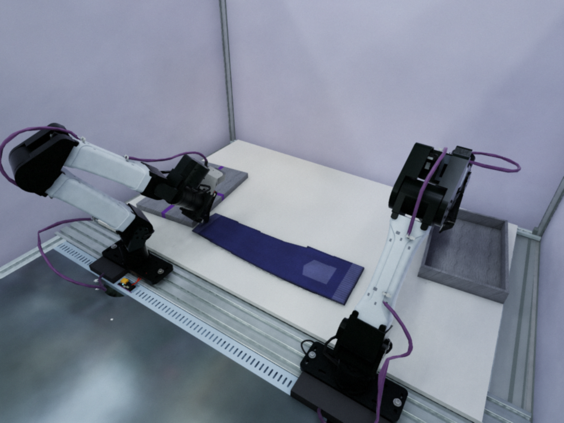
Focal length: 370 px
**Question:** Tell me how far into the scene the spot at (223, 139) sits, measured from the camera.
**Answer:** 1618 mm

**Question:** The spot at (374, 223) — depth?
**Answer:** 1158 mm

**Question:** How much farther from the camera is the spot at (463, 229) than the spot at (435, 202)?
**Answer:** 537 mm

